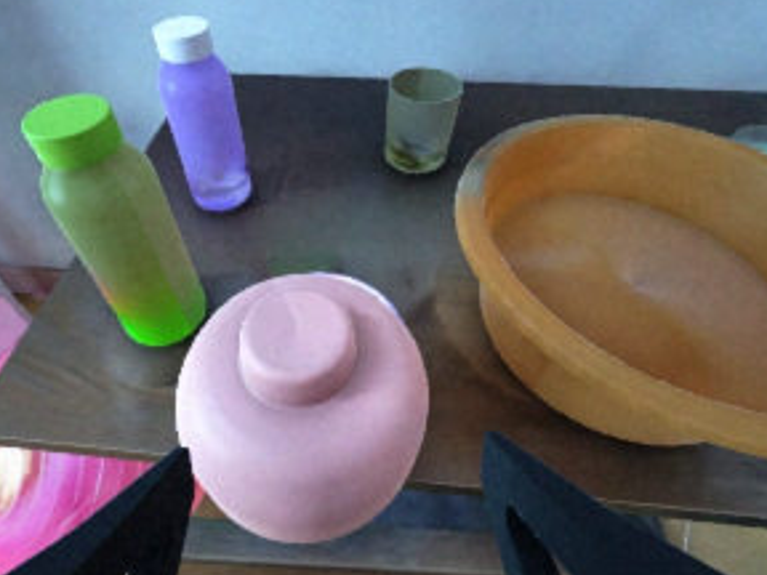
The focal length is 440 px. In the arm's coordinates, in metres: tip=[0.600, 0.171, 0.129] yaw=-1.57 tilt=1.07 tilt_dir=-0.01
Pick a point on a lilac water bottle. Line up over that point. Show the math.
Lilac water bottle: pixel (190, 105)
Spot straight below the gripper: (336, 519)
Offset right in the picture: about -0.126 m
Offset up in the picture: about 0.327 m
Picture right, in the arm's axes = (cos(yaw), sin(yaw)) = (cos(-1.57), sin(-1.57)) = (0.001, -1.000)
Picture up, in the arm's axes = (-sin(yaw), cos(yaw)) = (1.000, 0.001)
Move = offset right * picture right + offset up * picture up = -0.126 * (0.001, -1.000) + 0.327 * (1.000, 0.001) = (0.327, 0.126) m
New position = tip + move = (0.600, 0.171) + (0.327, 0.126) = (0.927, 0.297) m
Distance to move = sqrt(0.327^2 + 0.126^2) = 0.350 m
Already lined up (within 0.02 m)? 0.350 >= 0.02, so no
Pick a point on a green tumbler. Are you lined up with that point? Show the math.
Green tumbler: pixel (416, 107)
Spot straight below the gripper: (336, 519)
Offset right in the picture: about 0.094 m
Offset up in the picture: about 0.390 m
Picture right, in the arm's axes = (cos(yaw), sin(yaw)) = (cos(-1.57), sin(-1.57)) = (0.001, -1.000)
Picture up, in the arm's axes = (-sin(yaw), cos(yaw)) = (1.000, 0.001)
Move = offset right * picture right + offset up * picture up = 0.094 * (0.001, -1.000) + 0.390 * (1.000, 0.001) = (0.390, -0.094) m
New position = tip + move = (0.600, 0.171) + (0.390, -0.094) = (0.990, 0.077) m
Distance to move = sqrt(0.390^2 + (-0.094)^2) = 0.401 m
Lined up (within 0.02 m)? 0.401 >= 0.02, so no
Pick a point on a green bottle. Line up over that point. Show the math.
Green bottle: pixel (171, 304)
Spot straight below the gripper: (336, 519)
Offset right in the picture: about -0.128 m
Offset up in the picture: about 0.168 m
Picture right, in the arm's axes = (cos(yaw), sin(yaw)) = (cos(-1.57), sin(-1.57)) = (0.001, -1.000)
Picture up, in the arm's axes = (-sin(yaw), cos(yaw)) = (1.000, 0.001)
Move = offset right * picture right + offset up * picture up = -0.128 * (0.001, -1.000) + 0.168 * (1.000, 0.001) = (0.168, 0.128) m
New position = tip + move = (0.600, 0.171) + (0.168, 0.128) = (0.768, 0.299) m
Distance to move = sqrt(0.168^2 + 0.128^2) = 0.211 m
Already lined up (within 0.02 m)? 0.211 >= 0.02, so no
